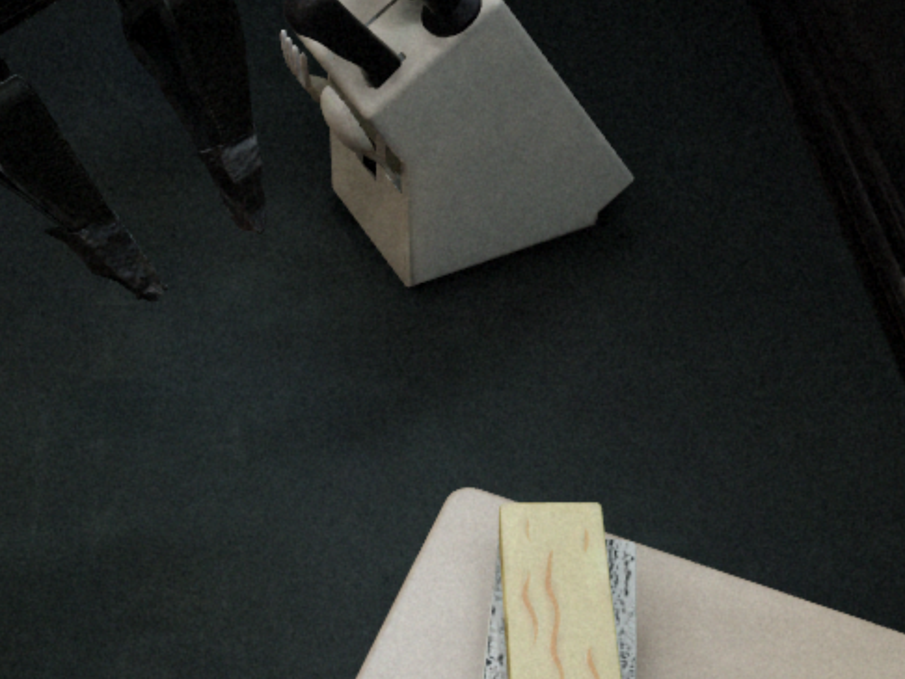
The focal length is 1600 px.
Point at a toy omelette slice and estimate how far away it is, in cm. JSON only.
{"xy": [576, 581], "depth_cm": 38.5}
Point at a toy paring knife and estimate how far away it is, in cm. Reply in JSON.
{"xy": [352, 39], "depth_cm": 56.7}
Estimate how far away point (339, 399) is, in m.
0.624
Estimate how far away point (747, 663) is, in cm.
40.6
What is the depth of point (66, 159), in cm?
45.5
